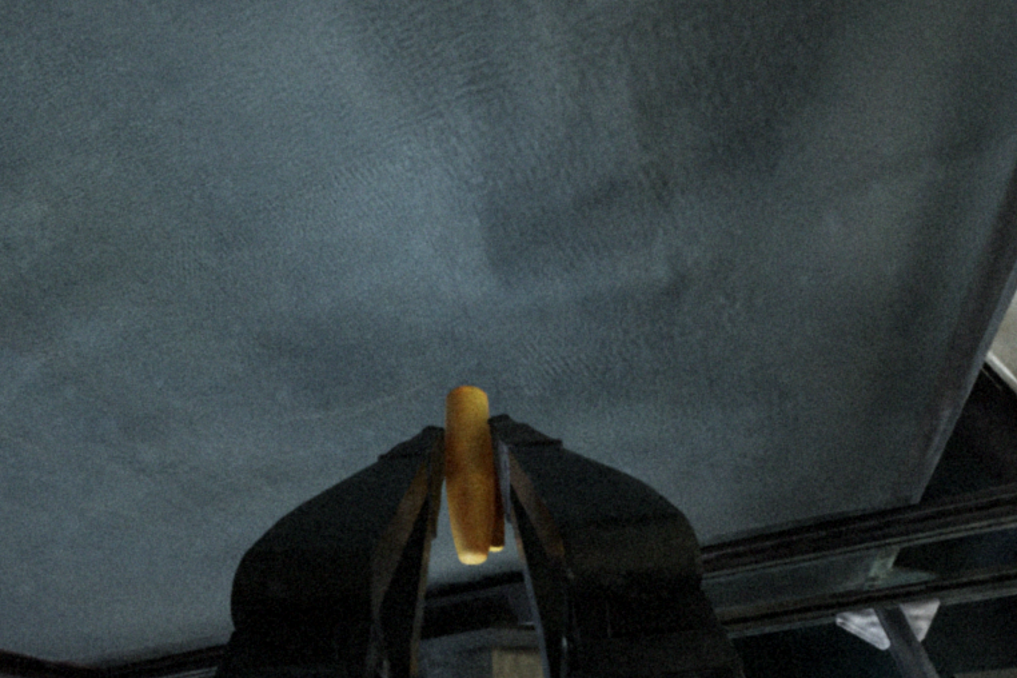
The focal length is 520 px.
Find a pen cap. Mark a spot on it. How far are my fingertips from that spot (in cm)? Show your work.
Where the fingertips would meet: at (466, 434), depth ≈ 15.2 cm
Pen cap: at (482, 503), depth ≈ 13.1 cm
Forward = object depth - fingertip depth = 13.1 - 15.2 = -2.1 cm
Right of the fingertips ≈ 0.5 cm
Down from the fingertips ≈ 1.6 cm
Total distance = sqrt(forward^2 + right^2 + down^2) = sqrt((-2.1)^2 + 0.5^2 + 1.6^2) = 2.7 cm
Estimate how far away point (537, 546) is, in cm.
11.8
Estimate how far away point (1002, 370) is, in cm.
58.6
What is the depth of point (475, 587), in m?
0.413
